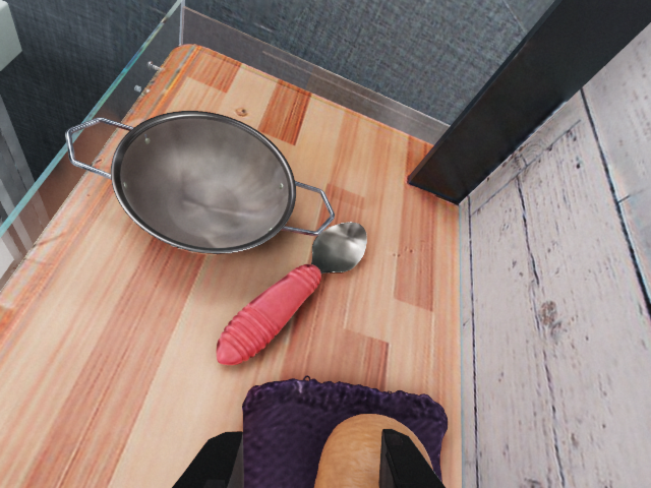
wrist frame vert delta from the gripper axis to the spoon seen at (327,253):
Up: 5.4 cm
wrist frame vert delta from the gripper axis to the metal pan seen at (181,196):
Up: 9.1 cm
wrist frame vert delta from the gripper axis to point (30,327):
Up: 3.3 cm
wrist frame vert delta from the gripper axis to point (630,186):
Up: 9.8 cm
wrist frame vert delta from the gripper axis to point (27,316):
Up: 3.8 cm
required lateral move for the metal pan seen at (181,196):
Left
